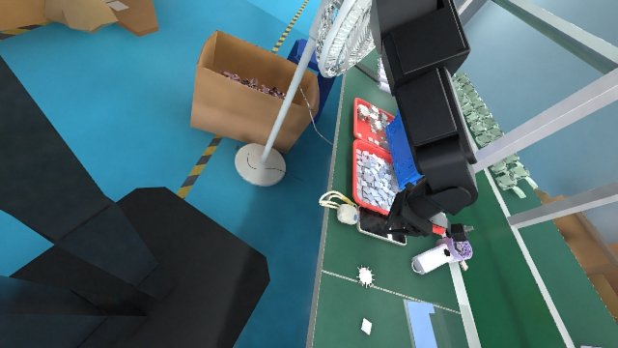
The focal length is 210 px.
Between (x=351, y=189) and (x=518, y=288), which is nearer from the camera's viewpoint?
(x=351, y=189)

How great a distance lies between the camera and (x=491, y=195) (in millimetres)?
927

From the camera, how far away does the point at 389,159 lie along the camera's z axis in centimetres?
71.1

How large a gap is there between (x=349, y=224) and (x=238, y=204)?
2.613 ft

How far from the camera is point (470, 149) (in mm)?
291

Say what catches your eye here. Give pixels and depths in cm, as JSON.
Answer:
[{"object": "spiked disc", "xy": [365, 274], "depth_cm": 46.0}, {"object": "handheld fan", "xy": [426, 261], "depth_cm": 52.2}, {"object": "white plush charm", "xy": [346, 216], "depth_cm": 49.1}]

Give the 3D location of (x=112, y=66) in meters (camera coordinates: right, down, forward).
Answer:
(-1.208, -0.662, 1.277)

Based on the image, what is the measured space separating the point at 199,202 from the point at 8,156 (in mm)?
1059

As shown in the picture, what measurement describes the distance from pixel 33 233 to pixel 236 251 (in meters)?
0.746

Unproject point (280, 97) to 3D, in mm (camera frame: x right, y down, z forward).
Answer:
(-179, -484, 1309)

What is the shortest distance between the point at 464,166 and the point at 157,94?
1.621m

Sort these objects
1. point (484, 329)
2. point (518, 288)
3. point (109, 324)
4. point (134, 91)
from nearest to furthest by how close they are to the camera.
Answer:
1. point (109, 324)
2. point (484, 329)
3. point (518, 288)
4. point (134, 91)

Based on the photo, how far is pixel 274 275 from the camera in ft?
3.380

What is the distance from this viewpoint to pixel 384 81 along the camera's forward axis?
42.00 inches

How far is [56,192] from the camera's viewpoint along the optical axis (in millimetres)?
137

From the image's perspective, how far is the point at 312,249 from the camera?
1183 millimetres

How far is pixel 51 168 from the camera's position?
0.410 feet

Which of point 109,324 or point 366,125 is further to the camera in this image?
point 366,125
